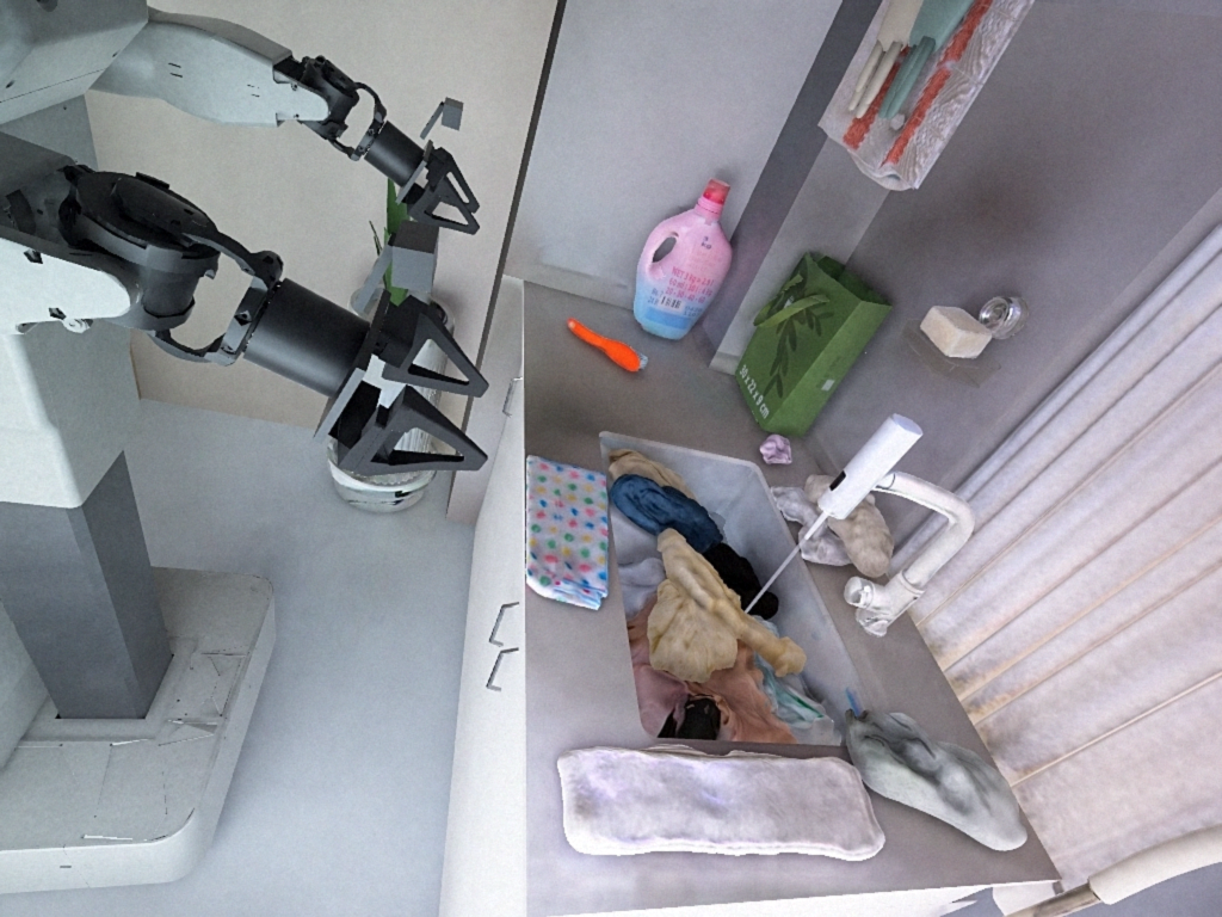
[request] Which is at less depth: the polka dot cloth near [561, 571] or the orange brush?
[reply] Pretty sure it's the polka dot cloth.
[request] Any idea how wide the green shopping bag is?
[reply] I'd say 21.1 cm.
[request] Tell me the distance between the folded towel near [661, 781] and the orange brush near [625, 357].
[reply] Around 79.4 cm, point to point.
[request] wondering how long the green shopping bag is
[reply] Maybe 34.2 cm.
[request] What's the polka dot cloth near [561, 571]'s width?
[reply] Somewhere near 11.2 cm.
